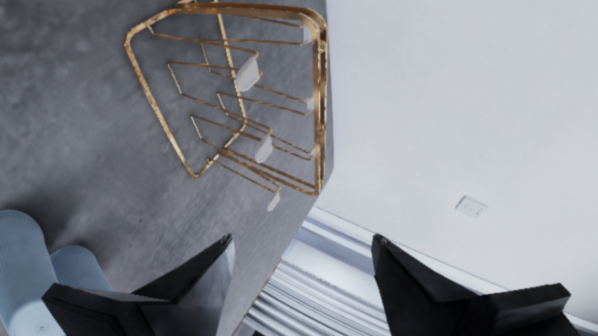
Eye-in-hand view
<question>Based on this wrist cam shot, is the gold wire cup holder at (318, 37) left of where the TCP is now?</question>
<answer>No</answer>
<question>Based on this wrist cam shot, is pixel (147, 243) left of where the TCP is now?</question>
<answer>Yes</answer>
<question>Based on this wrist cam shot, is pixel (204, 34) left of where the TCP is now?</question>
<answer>Yes</answer>
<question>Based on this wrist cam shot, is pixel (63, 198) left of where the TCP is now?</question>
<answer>Yes</answer>
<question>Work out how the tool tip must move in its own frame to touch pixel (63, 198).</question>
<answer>Move 23.9cm left, 1.9cm down and 8.0cm forward.</answer>
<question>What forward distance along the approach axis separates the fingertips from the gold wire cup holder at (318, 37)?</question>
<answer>That'd be 10.2cm.</answer>
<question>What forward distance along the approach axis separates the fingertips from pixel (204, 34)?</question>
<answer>22.8cm forward.</answer>
